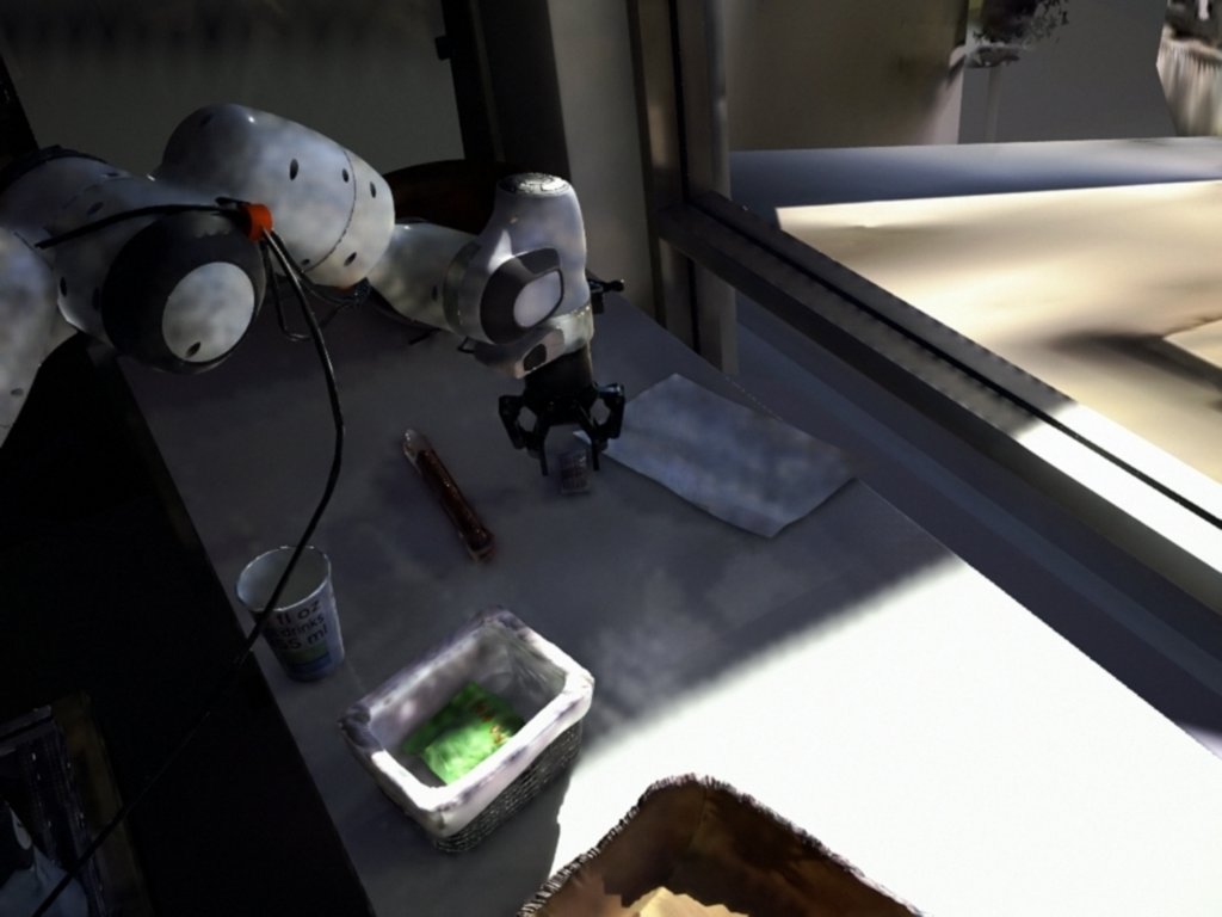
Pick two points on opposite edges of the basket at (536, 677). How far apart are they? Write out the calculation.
True size ≈ 18.8 cm
Edge pixels: (385, 797), (562, 652)
Size in the image = √((562 − 385)² + (797 − 652)²) = 229 px
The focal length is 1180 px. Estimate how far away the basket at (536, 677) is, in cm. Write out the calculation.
Depth = focal length × true size / size in the image = 1180 × 18.8 / 229 = 96.9 cm
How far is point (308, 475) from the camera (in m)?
1.411
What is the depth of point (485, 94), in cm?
181.0
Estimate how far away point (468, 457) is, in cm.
140.6
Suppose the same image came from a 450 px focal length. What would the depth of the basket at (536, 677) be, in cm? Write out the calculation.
Depth = focal length × true size / size in the image = 450 × 18.8 / 229 = 36.9 cm
